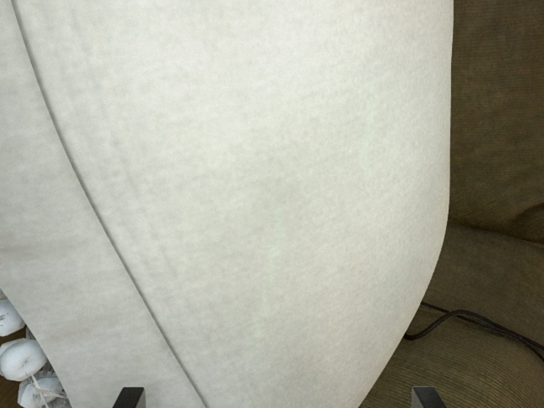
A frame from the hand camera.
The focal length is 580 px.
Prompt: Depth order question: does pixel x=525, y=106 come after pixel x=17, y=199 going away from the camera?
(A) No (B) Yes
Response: B

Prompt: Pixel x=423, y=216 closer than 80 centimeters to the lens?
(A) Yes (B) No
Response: A

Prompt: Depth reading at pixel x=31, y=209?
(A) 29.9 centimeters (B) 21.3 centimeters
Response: B

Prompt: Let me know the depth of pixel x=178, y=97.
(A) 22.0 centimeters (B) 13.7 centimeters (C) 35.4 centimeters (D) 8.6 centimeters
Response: A

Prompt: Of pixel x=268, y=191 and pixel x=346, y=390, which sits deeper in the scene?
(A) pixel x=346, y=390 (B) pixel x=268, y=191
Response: A

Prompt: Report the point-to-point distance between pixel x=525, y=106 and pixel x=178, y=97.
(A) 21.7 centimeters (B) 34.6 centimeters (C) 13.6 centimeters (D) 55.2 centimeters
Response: D

